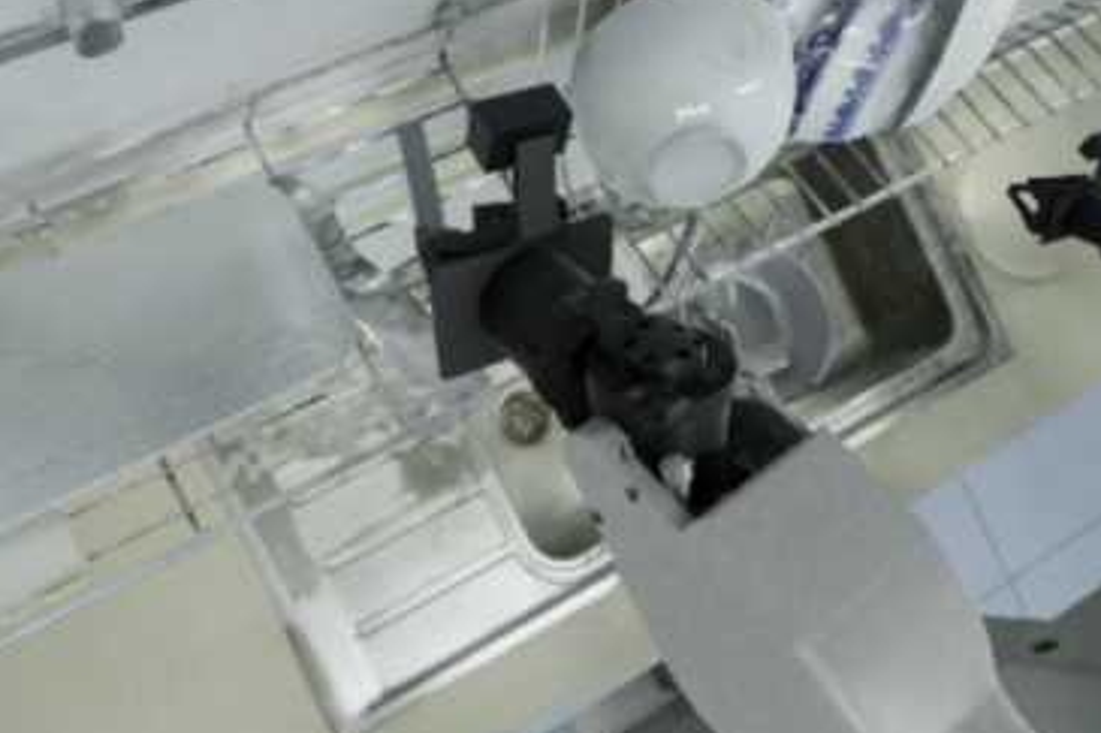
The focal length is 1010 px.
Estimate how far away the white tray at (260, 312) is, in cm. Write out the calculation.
Physical span ≈ 11.9 cm
Edges: (37, 265), (133, 466)
Span in the image = sqrt((133 - 37)^2 + (466 - 265)^2) = 223 px
Depth = focal length * physical span / span in the image = 1010 * 11.9 / 223 = 53.9 cm
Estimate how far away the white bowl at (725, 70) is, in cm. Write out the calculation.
Physical span ≈ 12.8 cm
Edges: (573, 93), (796, 93)
Span in the image = 796 - 573 = 223 px
Depth = focal length * physical span / span in the image = 1010 * 12.8 / 223 = 58.0 cm
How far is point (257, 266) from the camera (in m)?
0.565
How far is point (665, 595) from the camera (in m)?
0.414
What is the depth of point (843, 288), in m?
1.718
